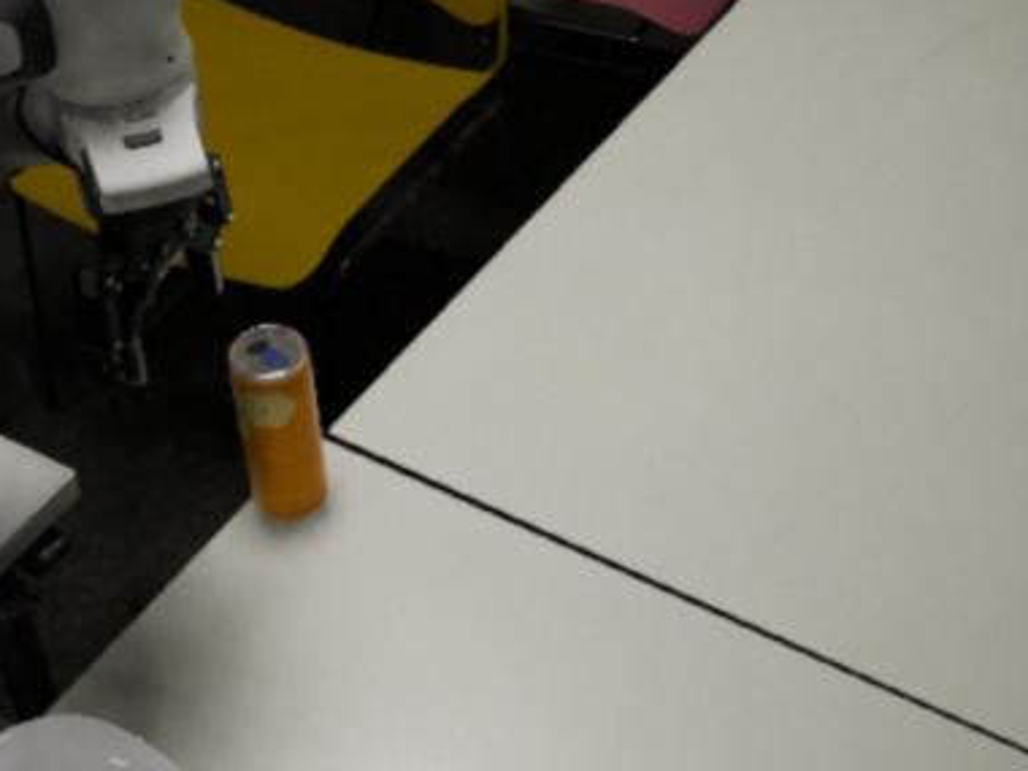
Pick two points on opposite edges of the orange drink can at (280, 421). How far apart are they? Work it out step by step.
True size: about 5.6 cm
Edges: (241, 428), (318, 415)
Size in the image = sqrt((318 - 241)^2 + (428 - 415)^2) = 78 px
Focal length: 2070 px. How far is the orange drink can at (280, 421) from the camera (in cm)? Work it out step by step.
Distance = focal length * true size / size in the image = 2070 * 5.6 / 78 = 148.6 cm
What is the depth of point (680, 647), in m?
1.410
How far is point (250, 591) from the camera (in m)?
1.484
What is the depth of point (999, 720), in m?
1.343
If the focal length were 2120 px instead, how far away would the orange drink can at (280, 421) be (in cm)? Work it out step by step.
Distance = focal length * true size / size in the image = 2120 * 5.6 / 78 = 152.2 cm
